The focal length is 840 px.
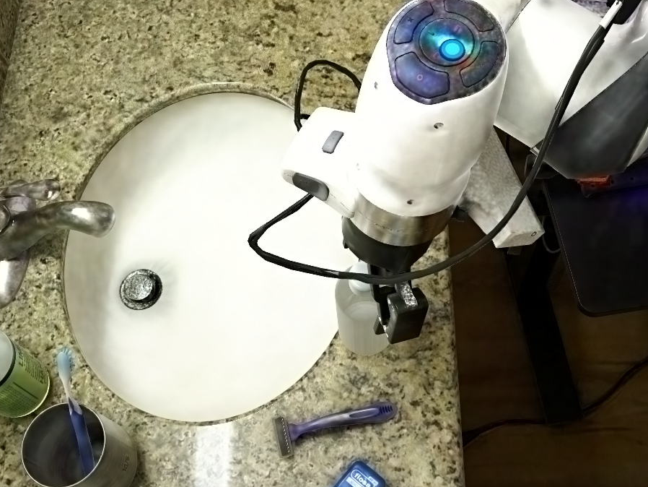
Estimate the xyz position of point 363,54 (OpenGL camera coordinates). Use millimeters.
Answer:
(49, 237, -1054)

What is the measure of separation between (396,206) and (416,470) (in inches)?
14.43

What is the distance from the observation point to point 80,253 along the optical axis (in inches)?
42.96

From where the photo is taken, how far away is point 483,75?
0.475 meters

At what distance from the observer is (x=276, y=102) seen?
3.486 ft

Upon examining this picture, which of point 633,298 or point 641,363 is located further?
point 641,363

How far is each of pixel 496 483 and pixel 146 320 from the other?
2.862 ft

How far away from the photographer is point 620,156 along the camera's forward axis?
538mm

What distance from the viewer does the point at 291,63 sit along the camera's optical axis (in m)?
1.056

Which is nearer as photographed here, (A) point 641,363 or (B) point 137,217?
(B) point 137,217

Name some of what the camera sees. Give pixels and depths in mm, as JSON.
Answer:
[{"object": "faucet", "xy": [1, 274], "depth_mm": 940}, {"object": "toothbrush", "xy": [83, 445], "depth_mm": 796}, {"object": "purple razor", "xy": [375, 414], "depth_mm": 847}]

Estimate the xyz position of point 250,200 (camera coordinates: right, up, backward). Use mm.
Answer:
(-100, 58, -1129)

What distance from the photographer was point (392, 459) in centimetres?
83.9

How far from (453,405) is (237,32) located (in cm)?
55.1

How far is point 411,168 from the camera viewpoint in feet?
1.716

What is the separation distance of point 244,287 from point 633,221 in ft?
1.644

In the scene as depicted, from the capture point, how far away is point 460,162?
52.4 centimetres

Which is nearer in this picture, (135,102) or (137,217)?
(135,102)
